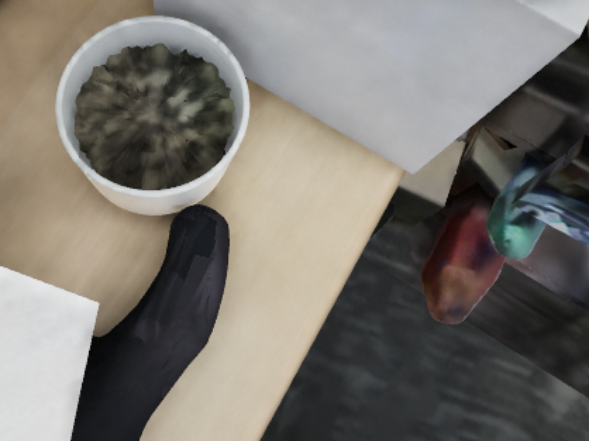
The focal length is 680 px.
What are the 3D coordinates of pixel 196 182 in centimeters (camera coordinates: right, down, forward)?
(-4.1, -1.6, 27.8)

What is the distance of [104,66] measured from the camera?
29.9cm

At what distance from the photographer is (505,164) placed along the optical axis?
3.799ft

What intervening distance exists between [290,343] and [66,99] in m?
0.153

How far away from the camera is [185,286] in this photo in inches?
11.39

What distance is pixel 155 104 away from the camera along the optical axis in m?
0.296

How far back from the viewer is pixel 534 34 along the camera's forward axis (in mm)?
220

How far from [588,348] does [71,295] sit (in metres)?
1.471

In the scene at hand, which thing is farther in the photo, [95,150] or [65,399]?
[95,150]

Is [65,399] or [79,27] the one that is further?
[79,27]

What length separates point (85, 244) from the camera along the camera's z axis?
1.050 ft

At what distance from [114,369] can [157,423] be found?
5.0cm

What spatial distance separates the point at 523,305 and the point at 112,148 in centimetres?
130.0

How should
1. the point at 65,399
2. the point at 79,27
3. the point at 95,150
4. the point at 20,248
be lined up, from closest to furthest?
1. the point at 65,399
2. the point at 95,150
3. the point at 20,248
4. the point at 79,27

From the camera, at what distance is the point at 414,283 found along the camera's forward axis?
4.665 ft

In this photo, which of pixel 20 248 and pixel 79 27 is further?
pixel 79 27

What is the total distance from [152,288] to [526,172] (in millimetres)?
954

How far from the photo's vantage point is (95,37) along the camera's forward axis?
11.17 inches

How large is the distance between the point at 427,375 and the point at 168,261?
45.88 inches

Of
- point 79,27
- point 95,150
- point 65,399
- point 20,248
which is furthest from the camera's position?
point 79,27

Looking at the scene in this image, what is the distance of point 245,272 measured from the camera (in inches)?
13.04

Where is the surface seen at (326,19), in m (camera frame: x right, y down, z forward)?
(0.012, -0.081, 0.268)

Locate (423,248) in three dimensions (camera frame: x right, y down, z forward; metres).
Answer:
(0.263, 0.056, 1.443)
